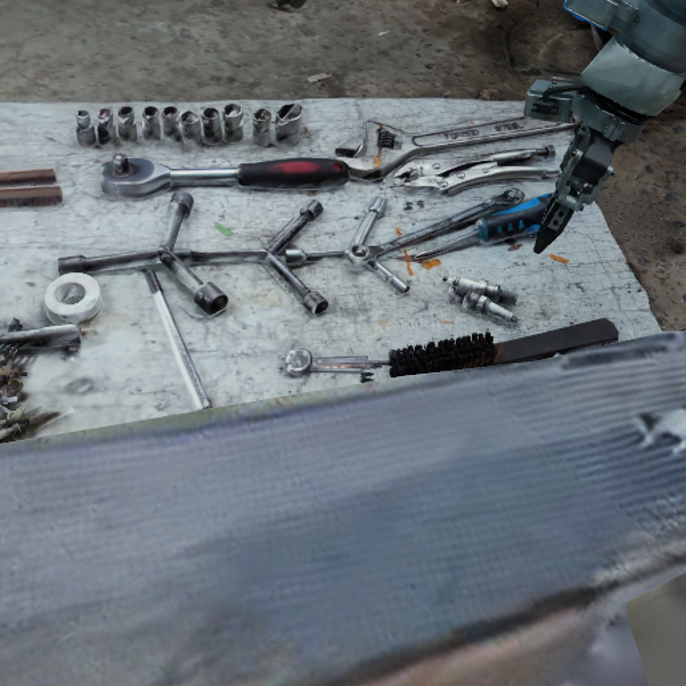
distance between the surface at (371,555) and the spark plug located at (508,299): 22.8 inches.
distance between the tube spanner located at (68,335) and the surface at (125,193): 8.3 inches.
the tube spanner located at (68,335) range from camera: 40.1 inches.
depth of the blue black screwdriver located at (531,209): 45.2 inches.
